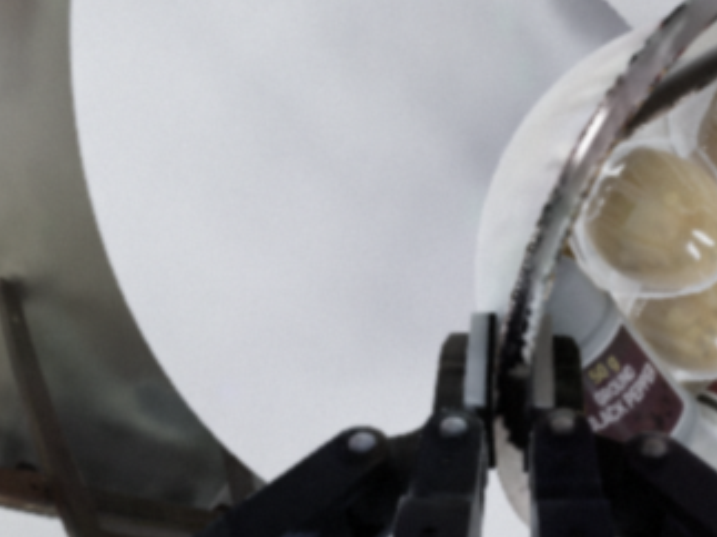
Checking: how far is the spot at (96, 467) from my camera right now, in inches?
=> 47.4 in
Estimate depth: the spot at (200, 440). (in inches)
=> 50.6 in
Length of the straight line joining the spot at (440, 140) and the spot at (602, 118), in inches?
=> 8.9 in
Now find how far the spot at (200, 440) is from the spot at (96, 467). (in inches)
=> 8.5 in
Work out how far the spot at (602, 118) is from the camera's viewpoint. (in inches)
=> 4.8 in
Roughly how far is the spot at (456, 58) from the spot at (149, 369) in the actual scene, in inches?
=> 39.0 in
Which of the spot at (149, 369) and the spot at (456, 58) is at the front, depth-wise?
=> the spot at (456, 58)
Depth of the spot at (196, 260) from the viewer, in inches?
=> 12.4 in
